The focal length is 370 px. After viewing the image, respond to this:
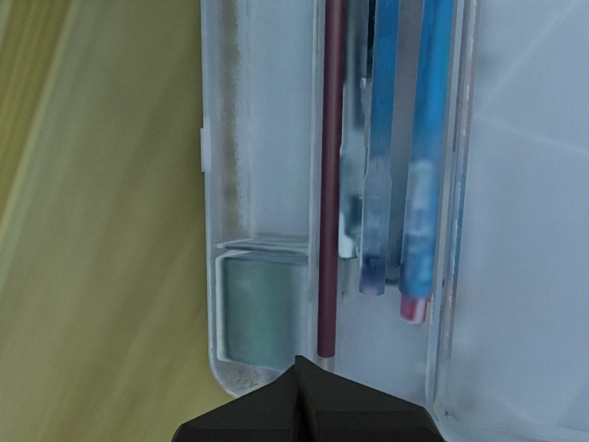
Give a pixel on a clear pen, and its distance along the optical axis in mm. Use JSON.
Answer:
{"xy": [352, 64], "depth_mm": 128}

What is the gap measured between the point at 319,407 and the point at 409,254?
8.0 centimetres

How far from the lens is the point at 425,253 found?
0.421ft

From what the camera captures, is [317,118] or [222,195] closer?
[317,118]

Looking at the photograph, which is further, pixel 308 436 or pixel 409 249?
pixel 409 249

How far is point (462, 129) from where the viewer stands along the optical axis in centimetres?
11.8

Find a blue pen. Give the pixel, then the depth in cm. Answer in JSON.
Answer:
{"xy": [416, 227], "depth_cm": 12.8}

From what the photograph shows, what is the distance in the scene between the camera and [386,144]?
0.425 ft

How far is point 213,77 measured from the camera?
5.55 inches

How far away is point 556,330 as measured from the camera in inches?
4.92

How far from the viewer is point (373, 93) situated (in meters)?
0.129

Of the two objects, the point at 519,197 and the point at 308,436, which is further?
the point at 519,197

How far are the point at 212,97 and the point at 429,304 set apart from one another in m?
0.114

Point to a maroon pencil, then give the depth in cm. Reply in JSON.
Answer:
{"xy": [331, 194], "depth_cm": 13.8}

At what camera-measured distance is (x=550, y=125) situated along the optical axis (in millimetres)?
117

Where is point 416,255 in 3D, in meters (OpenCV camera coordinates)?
(0.042, 0.012, 0.129)

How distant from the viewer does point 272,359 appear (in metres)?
0.147

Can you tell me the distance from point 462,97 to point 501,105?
0.013 m

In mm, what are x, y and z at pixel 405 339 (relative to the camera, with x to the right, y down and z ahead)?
(44, 47, 146)

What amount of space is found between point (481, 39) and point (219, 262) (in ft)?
0.390
